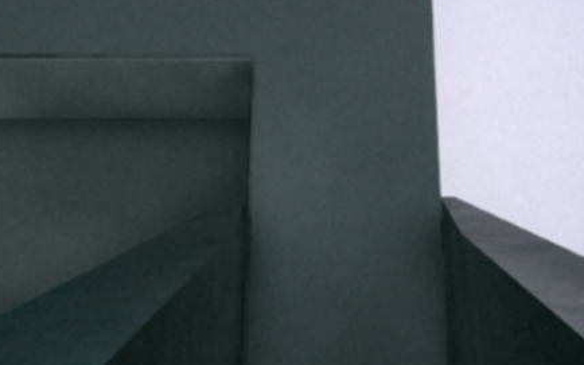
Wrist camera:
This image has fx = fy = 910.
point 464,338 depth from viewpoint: 3.2 inches
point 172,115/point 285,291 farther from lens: Point 172,115
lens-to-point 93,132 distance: 4.4 inches
